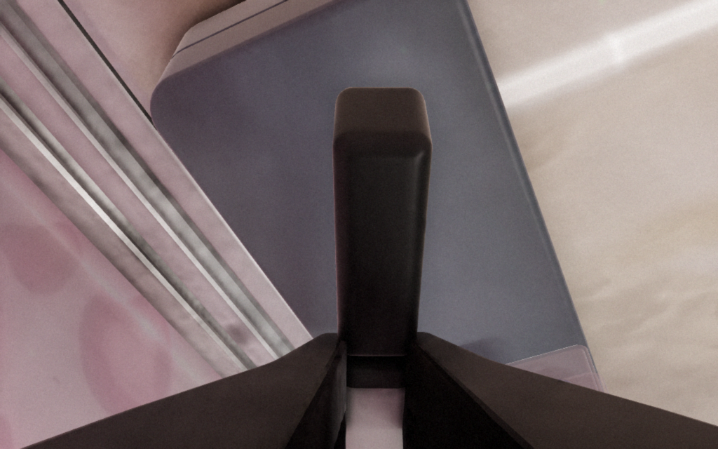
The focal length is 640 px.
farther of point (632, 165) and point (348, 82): point (632, 165)
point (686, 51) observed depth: 155 millimetres
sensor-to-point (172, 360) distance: 293 millimetres
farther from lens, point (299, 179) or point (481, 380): point (299, 179)
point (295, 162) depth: 137 millimetres
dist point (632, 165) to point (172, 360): 215 millimetres
